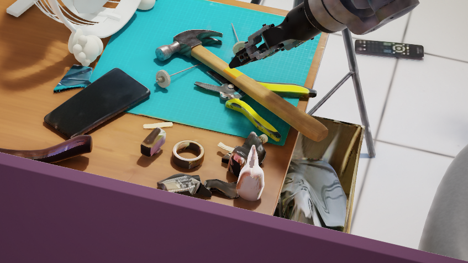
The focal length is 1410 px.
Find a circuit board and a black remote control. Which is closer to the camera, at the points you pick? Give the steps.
Circuit board: pixel (189, 185), depth ≈ 190.1 cm
Black remote control: pixel (396, 50), depth ≈ 288.6 cm
Compare the depths: 190.1 < 288.6
Closer to the camera: circuit board
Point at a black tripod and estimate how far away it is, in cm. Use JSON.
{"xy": [351, 63], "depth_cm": 253.5}
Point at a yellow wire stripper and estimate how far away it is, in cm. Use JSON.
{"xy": [232, 90], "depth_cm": 207.6}
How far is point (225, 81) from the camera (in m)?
2.096
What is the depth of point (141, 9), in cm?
222.3
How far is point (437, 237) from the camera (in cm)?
214.2
